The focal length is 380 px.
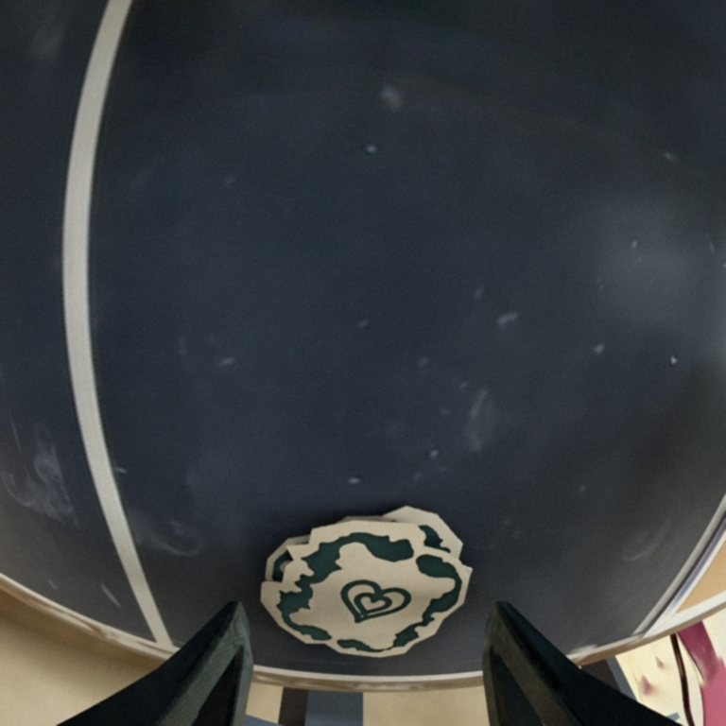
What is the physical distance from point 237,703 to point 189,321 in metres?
0.10

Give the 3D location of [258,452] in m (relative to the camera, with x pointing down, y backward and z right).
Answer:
(0.020, -0.082, -0.024)

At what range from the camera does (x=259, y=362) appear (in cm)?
7.6

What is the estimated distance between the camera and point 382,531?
8.3 cm

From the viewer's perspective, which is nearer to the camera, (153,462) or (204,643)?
(204,643)

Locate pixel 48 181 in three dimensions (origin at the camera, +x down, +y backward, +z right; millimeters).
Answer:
(-44, -62, -77)

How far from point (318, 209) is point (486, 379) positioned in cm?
4.9

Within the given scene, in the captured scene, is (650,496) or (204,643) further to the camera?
(650,496)

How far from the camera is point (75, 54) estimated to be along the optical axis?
52 mm

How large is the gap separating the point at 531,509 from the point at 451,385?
0.147ft

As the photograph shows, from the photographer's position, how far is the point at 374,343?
75 millimetres

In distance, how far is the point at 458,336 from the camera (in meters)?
0.07

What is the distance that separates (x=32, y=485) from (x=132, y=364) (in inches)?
2.86

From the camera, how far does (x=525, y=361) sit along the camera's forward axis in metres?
0.08

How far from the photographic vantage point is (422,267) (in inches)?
2.78

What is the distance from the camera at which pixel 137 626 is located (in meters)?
0.11

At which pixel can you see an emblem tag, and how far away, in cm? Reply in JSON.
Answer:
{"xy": [390, 597], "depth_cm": 9.1}
